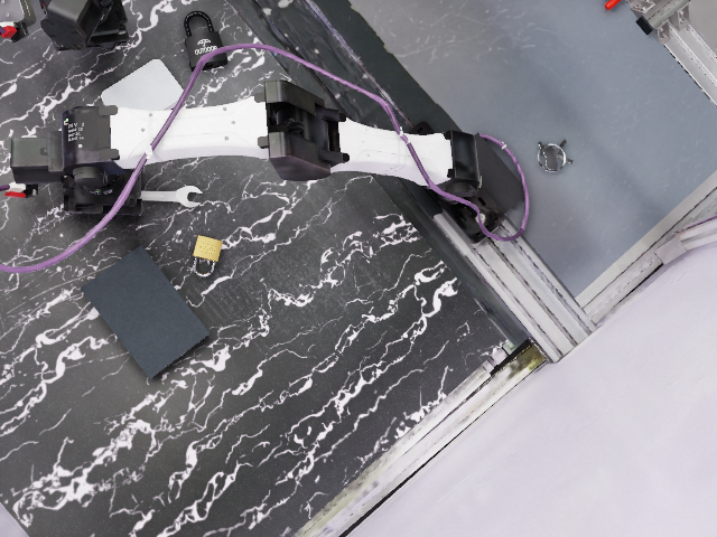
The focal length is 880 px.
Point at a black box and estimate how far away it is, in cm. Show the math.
Position in the image: (115, 297)
Opposite edges: (110, 266), (180, 356)
Apparent span = sqrt((180 - 110)^2 + (356 - 266)^2) = 114 px
Physical span: about 16.0 cm
Distance from the camera = focal length * physical span / apparent span = 880 * 16.0 / 114 = 123.5 cm
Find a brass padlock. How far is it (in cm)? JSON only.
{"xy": [203, 248], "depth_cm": 127.2}
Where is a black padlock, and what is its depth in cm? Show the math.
Position in the image: (205, 44)
Opposite edges: (184, 42), (219, 36)
Apparent span = sqrt((219 - 184)^2 + (42 - 36)^2) = 36 px
Physical span: about 5.2 cm
Distance from the camera = focal length * physical span / apparent span = 880 * 5.2 / 36 = 127.1 cm
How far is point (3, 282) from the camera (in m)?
1.23
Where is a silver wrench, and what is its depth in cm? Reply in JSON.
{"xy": [178, 194], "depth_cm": 128.5}
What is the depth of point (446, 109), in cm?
138.6
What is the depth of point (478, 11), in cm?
142.2
